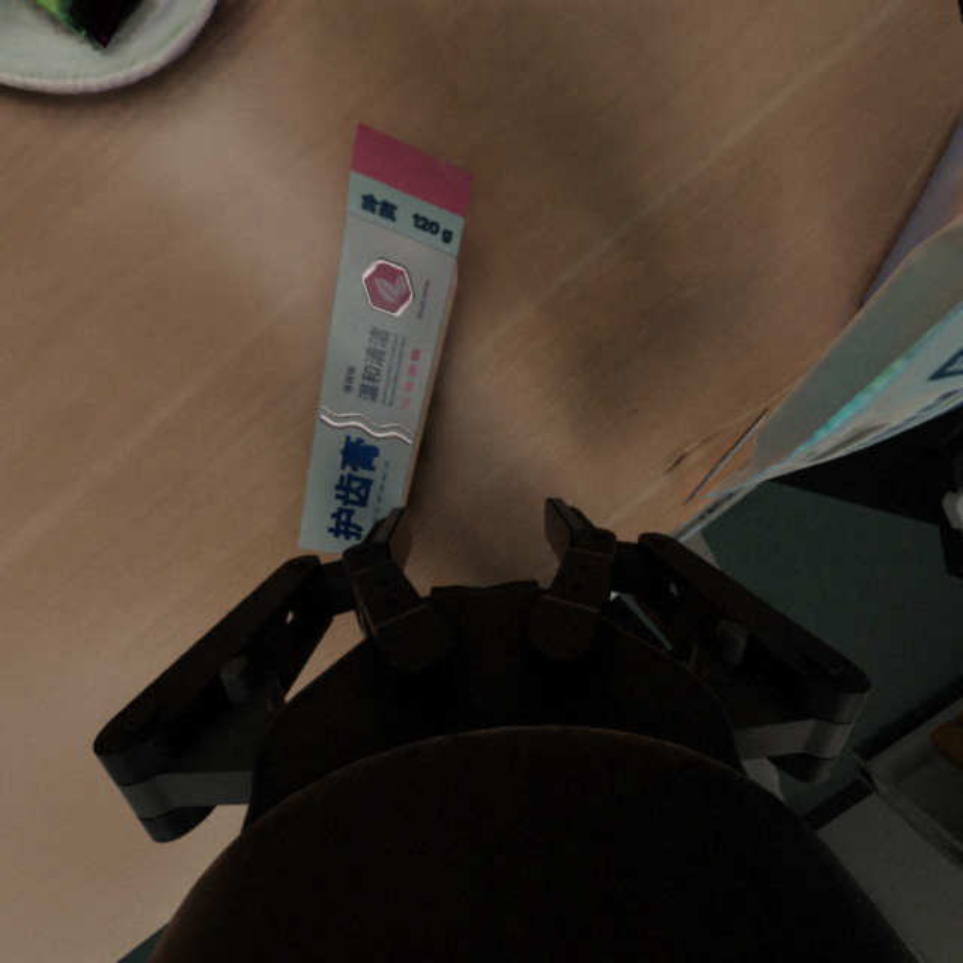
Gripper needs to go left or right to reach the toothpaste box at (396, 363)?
left

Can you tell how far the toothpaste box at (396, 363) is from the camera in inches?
6.7

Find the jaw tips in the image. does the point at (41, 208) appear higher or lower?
higher

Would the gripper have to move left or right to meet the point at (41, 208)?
left

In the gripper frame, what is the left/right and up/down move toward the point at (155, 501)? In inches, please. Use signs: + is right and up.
-8.7, -0.5

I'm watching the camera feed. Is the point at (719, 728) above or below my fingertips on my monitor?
below

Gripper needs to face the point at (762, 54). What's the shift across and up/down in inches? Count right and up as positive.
7.4, 10.5

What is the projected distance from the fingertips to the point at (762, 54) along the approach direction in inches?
4.7

